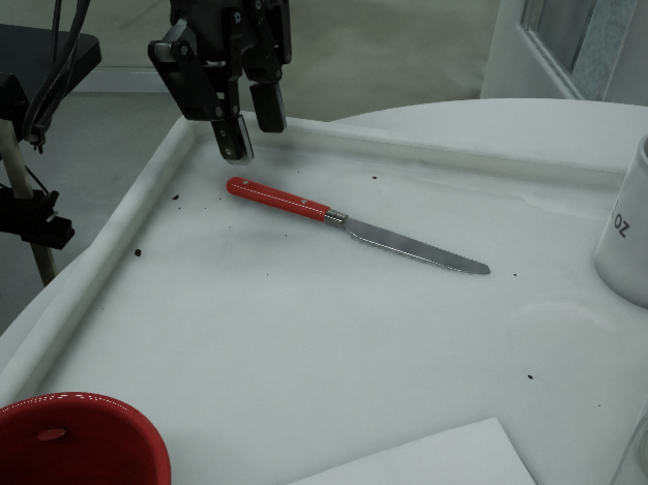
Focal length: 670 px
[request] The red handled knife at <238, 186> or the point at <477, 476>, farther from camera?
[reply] the red handled knife at <238, 186>
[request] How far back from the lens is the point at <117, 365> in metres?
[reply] about 0.393 m
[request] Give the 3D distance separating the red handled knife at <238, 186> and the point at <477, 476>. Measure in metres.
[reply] about 0.279 m
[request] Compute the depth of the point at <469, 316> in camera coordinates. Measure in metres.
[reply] about 0.438 m
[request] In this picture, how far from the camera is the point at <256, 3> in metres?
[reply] about 0.442 m
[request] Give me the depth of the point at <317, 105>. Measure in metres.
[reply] about 2.168 m
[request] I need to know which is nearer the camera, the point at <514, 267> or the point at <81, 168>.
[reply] the point at <514, 267>
